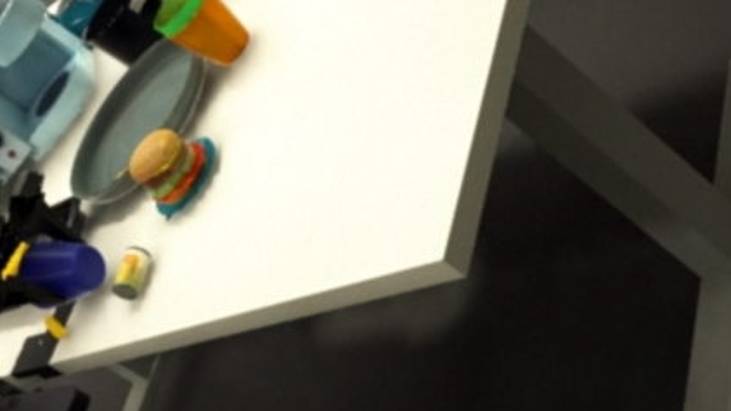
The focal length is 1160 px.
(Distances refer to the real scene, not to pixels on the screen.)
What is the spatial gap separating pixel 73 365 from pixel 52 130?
1.771ft

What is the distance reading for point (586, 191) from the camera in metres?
1.982

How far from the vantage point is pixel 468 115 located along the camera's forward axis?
93.9cm

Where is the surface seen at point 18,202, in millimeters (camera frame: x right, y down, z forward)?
(-394, -3, 1282)

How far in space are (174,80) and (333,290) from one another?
23.86 inches

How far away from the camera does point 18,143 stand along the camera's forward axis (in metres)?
1.690

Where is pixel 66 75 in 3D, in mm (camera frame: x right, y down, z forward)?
(-455, -198, 1722)

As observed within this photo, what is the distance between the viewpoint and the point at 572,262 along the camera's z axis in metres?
1.915

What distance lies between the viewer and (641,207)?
4.802ft

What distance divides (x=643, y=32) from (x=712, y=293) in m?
0.691

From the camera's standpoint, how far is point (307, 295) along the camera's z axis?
0.969 meters

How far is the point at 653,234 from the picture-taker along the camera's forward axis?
1509 mm

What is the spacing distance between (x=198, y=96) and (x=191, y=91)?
1.5 centimetres

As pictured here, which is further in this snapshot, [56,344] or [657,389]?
[657,389]

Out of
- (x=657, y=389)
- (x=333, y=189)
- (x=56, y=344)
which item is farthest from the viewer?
(x=657, y=389)

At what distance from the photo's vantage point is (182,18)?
4.274ft

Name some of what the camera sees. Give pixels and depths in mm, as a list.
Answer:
- blue cup [87,269]: 1257 mm
- orange cup [217,45]: 1336 mm
- toy hamburger [163,176]: 1217 mm

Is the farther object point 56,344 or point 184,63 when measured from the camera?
point 184,63
